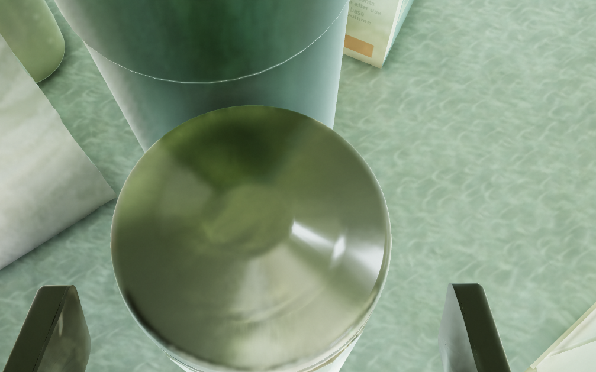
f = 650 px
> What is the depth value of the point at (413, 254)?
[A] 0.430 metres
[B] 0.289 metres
[B] 0.289 metres
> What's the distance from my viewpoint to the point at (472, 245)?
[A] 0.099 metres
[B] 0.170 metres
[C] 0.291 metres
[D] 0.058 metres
[C] 0.291 metres
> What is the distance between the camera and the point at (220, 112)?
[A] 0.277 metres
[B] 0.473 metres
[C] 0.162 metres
[C] 0.162 metres
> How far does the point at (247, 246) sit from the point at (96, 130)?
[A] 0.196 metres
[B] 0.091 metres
[A] 0.196 metres
